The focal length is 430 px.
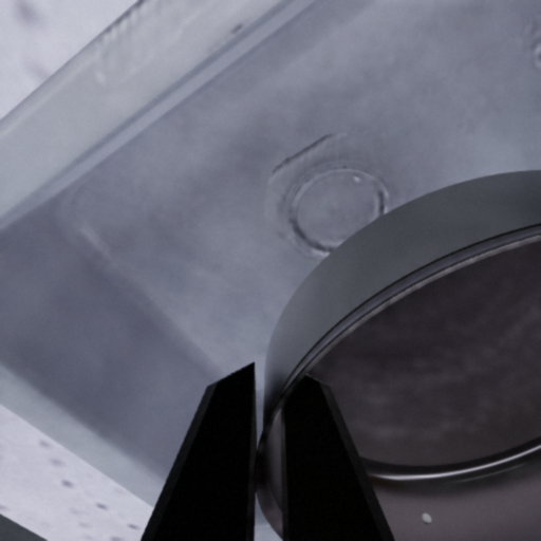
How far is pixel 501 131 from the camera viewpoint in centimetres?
16.2

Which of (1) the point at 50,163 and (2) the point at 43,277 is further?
(2) the point at 43,277

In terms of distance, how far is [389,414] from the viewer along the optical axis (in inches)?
4.32

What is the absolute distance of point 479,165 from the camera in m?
0.169

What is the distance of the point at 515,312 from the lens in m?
0.094

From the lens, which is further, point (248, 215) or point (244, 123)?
point (248, 215)

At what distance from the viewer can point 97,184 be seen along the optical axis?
0.171 meters

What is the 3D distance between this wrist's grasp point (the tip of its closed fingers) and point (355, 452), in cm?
2.7

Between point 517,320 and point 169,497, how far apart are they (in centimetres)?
8.0

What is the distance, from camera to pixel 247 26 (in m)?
0.084

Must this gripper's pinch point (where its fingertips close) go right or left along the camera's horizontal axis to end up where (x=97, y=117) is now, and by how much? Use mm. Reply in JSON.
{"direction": "left", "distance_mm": 37}

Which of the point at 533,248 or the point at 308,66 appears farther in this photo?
the point at 308,66

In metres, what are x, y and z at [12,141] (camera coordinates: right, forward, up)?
(-0.057, 0.094, 0.028)

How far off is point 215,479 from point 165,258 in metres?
0.140

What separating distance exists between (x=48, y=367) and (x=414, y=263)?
5.14 inches

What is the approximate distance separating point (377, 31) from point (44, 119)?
0.110m

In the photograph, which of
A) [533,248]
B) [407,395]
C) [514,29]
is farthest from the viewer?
[514,29]

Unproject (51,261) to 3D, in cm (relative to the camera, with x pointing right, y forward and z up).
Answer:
(-8.4, 16.4, 0.3)

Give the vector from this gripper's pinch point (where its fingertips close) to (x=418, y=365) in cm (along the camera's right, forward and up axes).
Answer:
(3.5, 1.0, 0.6)

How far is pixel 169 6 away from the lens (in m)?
0.081

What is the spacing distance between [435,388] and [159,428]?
0.116 m

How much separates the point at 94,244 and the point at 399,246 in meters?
0.152

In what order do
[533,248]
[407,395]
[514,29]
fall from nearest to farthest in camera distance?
[533,248] → [407,395] → [514,29]

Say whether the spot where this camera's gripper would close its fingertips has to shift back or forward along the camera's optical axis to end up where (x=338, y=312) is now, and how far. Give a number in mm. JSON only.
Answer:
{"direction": "back", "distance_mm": 24}

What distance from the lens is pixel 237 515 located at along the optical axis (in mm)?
57

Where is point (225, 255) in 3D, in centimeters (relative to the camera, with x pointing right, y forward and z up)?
(-2.0, 19.0, 0.7)

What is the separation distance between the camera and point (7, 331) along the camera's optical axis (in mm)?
137
